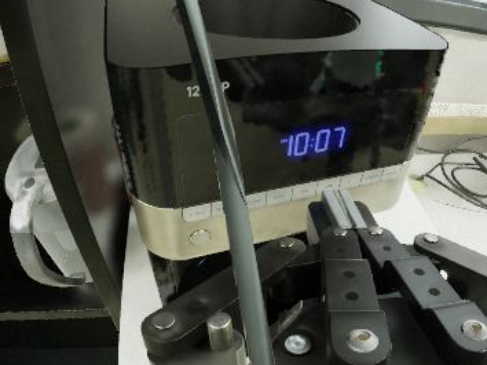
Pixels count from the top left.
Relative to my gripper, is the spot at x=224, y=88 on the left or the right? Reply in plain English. Should be left.
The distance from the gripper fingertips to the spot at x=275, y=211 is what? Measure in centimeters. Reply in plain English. Distance is 7.0 cm.
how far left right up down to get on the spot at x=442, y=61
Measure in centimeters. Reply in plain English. Move 7.6 cm right and 6.5 cm up.
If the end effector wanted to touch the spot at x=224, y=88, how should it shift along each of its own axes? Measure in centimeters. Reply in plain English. Shift 4.8 cm left, 4.9 cm up and 2.2 cm forward.
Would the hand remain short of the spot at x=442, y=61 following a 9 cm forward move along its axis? No.
